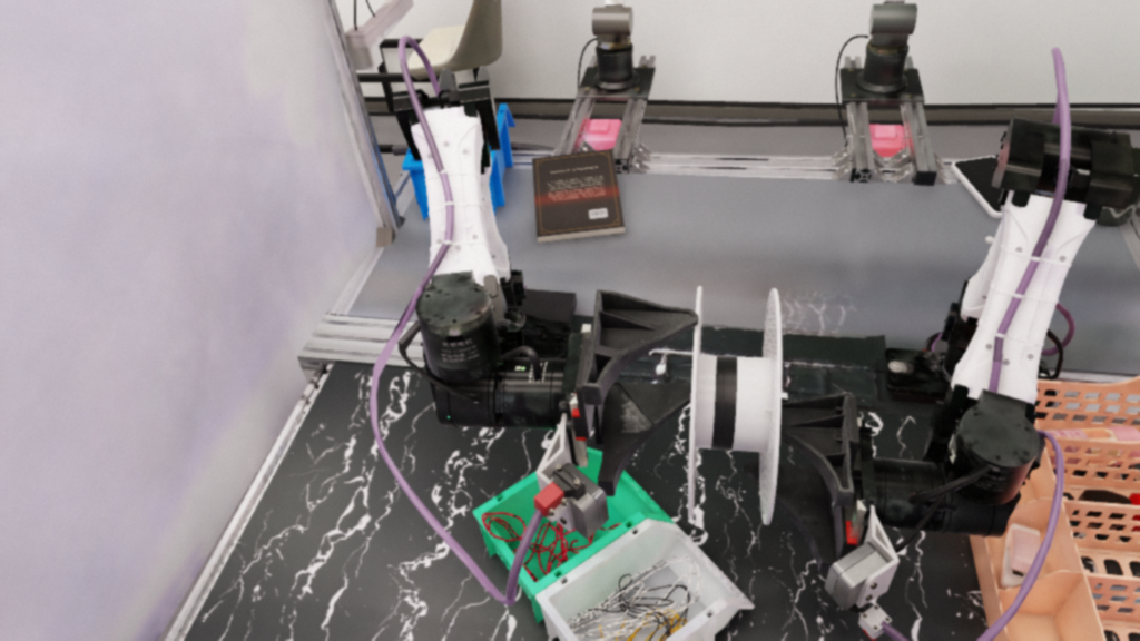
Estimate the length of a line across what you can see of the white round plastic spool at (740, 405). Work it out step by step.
Real span ≈ 6.6 cm
Opposite edges: (690, 403), (781, 407)
Apparent span = √((781 − 690)² + (407 − 403)²) = 91 px
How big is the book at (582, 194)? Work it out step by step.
Real span ≈ 14.3 cm
Opposite edges: (534, 200), (618, 190)
Apparent span = √((618 − 534)² + (200 − 190)²) = 85 px
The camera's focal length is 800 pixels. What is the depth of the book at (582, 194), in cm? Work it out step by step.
Depth = focal length × real span ÷ apparent span = 800 × 14.3 ÷ 85 = 134.6 cm
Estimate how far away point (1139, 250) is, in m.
1.181
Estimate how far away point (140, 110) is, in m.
0.799
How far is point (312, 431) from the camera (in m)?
1.066
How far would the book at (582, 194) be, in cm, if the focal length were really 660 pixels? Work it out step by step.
Depth = focal length × real span ÷ apparent span = 660 × 14.3 ÷ 85 = 111.0 cm
